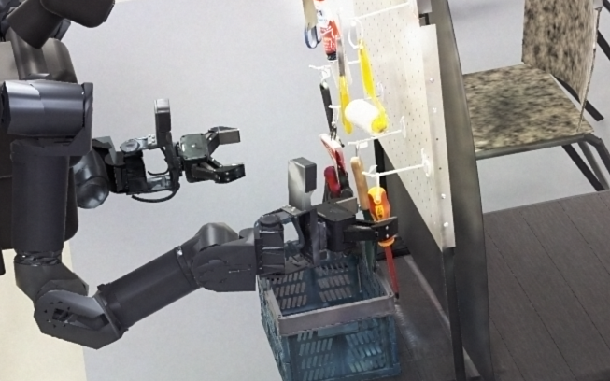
quick q: the yellow handled pliers @ (344, 104) under 9 ft from the cam? Reply YES or NO.
Answer: NO
Please tell me the depth of the blue basket @ (361, 326) as seen from the camera.
Answer: about 12.3 ft
I'd like the distance from the camera to the spot at (540, 124).
Answer: about 18.0 ft
